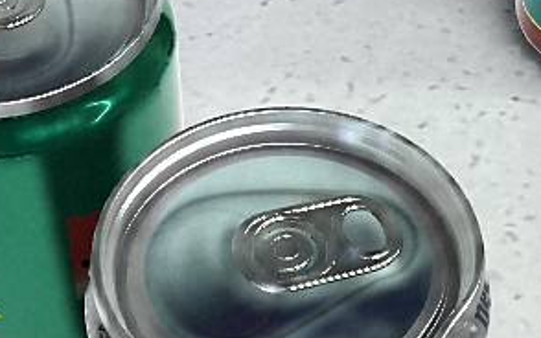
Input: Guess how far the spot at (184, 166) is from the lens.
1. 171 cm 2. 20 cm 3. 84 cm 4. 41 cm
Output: 2
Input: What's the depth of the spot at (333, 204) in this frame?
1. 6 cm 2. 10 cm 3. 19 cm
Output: 3
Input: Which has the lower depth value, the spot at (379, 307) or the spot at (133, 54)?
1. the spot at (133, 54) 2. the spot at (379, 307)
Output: 2
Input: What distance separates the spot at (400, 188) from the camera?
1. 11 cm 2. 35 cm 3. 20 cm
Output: 3
